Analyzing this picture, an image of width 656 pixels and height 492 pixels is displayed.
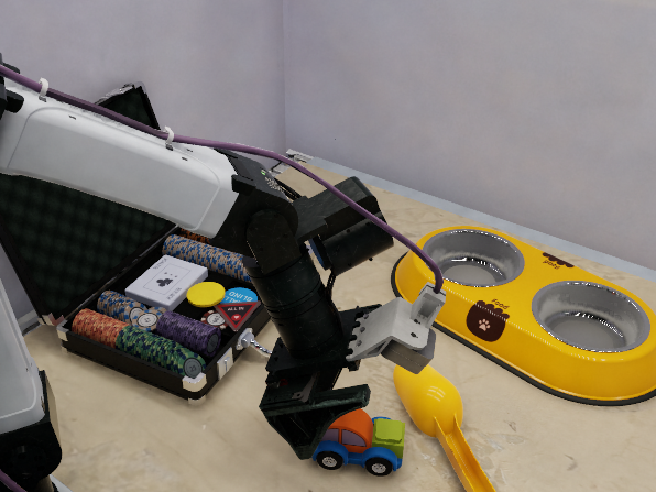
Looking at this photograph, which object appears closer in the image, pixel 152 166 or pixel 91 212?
pixel 152 166

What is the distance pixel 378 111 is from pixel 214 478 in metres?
0.692

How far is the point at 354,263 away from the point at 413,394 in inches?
8.84

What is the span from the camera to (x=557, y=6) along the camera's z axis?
3.198ft

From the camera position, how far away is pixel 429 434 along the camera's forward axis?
79.2cm

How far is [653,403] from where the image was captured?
845 mm

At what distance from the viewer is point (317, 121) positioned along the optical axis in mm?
1308

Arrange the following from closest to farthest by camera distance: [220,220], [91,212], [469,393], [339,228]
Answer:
[220,220] → [339,228] → [469,393] → [91,212]

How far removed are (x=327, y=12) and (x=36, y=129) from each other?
2.623 ft

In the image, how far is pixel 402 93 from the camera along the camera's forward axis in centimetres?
117.6

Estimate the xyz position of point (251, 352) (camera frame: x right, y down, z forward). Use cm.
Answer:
(-9.5, 13.2, 90.0)

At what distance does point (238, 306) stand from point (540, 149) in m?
0.499

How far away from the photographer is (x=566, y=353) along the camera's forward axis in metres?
0.846

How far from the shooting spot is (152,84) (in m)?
1.063

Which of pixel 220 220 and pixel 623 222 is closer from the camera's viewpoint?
pixel 220 220

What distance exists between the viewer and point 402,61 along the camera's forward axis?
1149 millimetres

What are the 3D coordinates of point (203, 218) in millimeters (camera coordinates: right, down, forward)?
(-96, -21, 554)
